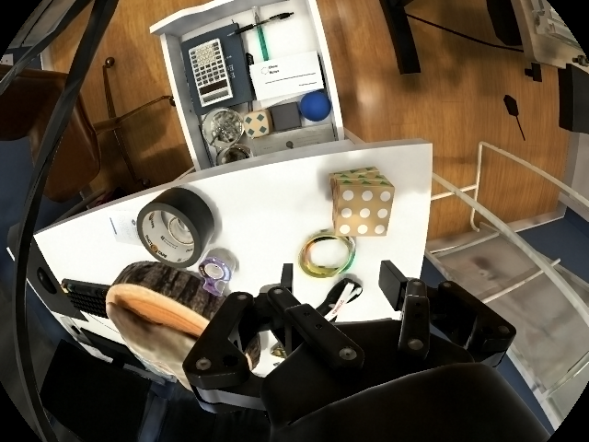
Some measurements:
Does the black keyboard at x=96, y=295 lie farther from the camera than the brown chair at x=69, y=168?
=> No.
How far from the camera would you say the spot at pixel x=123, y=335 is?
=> 27.8 cm.
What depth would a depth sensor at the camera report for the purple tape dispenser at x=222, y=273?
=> 32.6 cm.
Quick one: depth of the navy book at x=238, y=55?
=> 36.9 cm.
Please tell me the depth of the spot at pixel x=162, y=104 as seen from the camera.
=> 87.8 cm.
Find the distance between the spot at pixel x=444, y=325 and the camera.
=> 10.6 cm.
